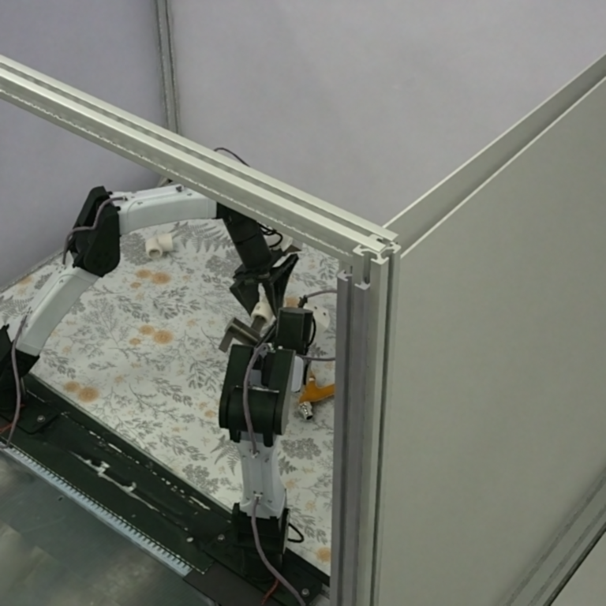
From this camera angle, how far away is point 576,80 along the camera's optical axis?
4.451 ft

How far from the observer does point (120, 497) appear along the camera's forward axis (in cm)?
210.4

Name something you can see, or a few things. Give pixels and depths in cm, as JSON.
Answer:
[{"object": "grey metal faucet", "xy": [250, 335], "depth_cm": 222.5}, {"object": "orange water faucet", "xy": [315, 394], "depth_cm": 226.9}]

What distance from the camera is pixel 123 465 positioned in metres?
2.167

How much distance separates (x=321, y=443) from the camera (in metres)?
2.208

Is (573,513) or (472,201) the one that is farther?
(573,513)

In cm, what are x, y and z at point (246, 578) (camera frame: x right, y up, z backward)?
(-9.0, -44.1, -196.7)

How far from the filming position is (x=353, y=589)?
129.5 centimetres

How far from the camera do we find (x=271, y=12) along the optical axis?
2.434 metres

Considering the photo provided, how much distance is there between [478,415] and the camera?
1.491 metres

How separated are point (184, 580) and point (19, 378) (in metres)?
0.497

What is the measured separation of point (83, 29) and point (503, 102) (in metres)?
0.875

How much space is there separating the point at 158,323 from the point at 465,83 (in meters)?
0.765

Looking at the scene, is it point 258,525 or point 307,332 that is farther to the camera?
point 307,332

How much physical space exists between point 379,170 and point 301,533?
79.2cm

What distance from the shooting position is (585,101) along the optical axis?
1.348m

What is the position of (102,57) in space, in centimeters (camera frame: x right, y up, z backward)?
(-41.8, 51.2, -256.0)

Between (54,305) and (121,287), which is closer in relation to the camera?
(54,305)
